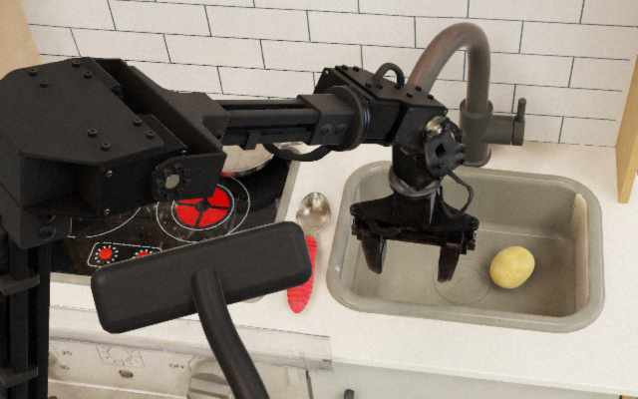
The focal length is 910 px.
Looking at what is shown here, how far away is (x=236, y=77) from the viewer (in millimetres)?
930

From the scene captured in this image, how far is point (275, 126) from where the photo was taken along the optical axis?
1.775 ft

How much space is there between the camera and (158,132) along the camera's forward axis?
17.39 inches

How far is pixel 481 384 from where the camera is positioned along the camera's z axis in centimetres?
77.6

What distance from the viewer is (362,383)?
81.0 centimetres

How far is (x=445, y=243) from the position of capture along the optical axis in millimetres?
721

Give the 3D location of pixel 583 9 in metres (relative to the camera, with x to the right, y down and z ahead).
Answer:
(0.232, -0.167, 0.798)

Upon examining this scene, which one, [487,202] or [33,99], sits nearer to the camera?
[33,99]

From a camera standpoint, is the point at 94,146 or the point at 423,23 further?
the point at 423,23

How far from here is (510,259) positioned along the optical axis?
862 millimetres

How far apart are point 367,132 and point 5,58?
0.471m

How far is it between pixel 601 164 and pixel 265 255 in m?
0.605

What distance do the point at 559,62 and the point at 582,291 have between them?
0.697 ft

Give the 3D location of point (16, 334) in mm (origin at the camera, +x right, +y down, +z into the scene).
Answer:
(-162, 72, 488)

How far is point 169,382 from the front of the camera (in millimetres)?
871

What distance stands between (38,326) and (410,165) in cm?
29.1

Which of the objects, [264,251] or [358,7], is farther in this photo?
[358,7]
